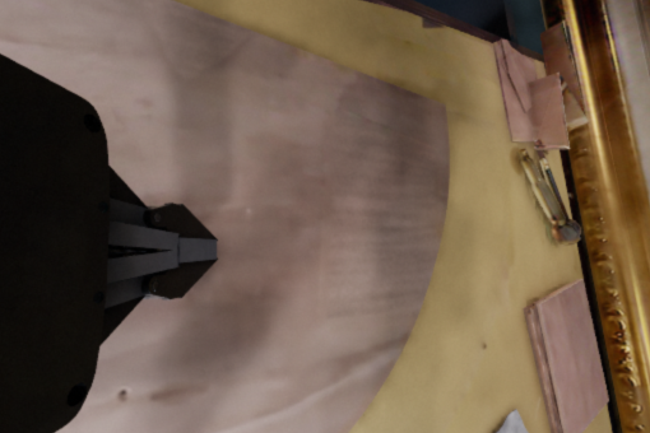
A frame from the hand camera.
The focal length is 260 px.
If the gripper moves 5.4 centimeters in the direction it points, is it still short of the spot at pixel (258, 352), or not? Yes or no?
No.
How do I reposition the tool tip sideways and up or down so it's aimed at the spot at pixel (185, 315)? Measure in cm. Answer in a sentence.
For a straight-on approach to the spot at pixel (185, 315), shift the end effector 1.1 centimeters to the left and 4.2 centimeters down.
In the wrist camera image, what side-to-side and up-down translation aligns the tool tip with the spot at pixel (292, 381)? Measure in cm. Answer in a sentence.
The sideways and vertical offset from the gripper's axis to the spot at pixel (292, 381) is 5.1 centimeters to the right and 9.7 centimeters down.
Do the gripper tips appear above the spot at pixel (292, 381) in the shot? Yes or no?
Yes.
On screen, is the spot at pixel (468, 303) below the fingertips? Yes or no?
Yes.
